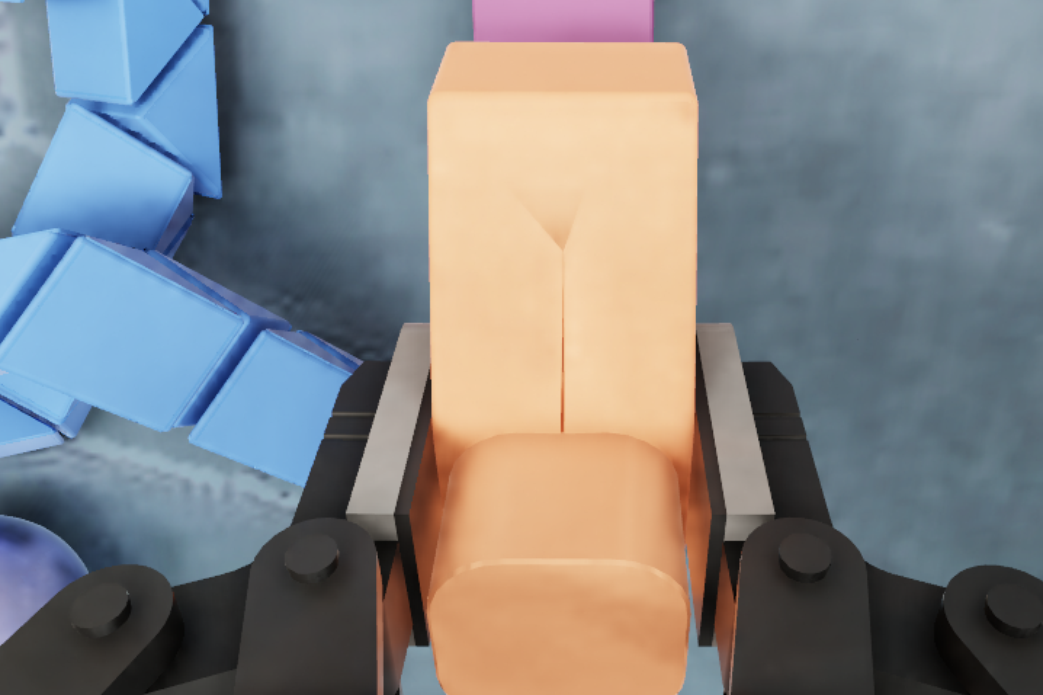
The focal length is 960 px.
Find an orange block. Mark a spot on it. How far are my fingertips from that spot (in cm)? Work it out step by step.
Where the fingertips would meet: at (568, 404), depth ~ 13.1 cm
Orange block: at (562, 221), depth ~ 11.0 cm
Ahead = object depth - fingertip depth = 11.0 - 13.1 = -2.1 cm
Right of the fingertips ~ 0.0 cm
Down from the fingertips ~ -2.3 cm
Total distance = sqrt(ahead**2 + right**2 + down**2) = sqrt((-2.1)**2 + 0.0**2 + (-2.3)**2) = 3.1 cm
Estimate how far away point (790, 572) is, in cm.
9.1
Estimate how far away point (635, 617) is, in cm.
10.1
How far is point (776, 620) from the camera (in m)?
0.088
